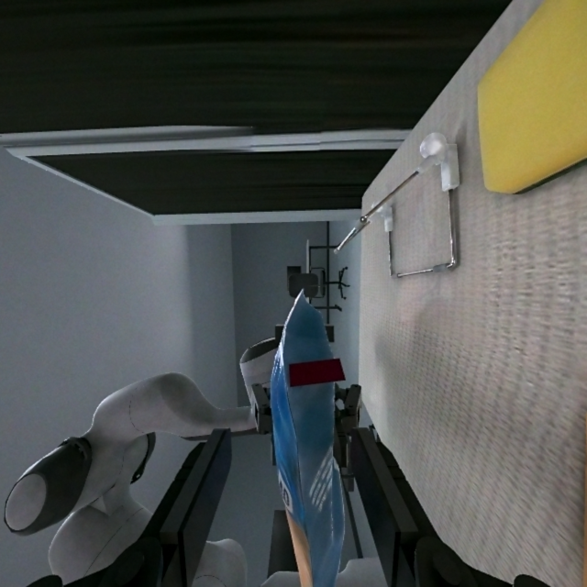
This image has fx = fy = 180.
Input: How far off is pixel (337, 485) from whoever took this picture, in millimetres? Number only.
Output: 114
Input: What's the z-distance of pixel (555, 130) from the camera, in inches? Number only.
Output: 4.2
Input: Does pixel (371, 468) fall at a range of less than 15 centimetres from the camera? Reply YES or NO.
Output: YES
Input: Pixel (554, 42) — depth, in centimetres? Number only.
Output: 10.4
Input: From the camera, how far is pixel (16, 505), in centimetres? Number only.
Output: 27.5
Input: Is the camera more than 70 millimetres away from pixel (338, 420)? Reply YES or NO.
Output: YES
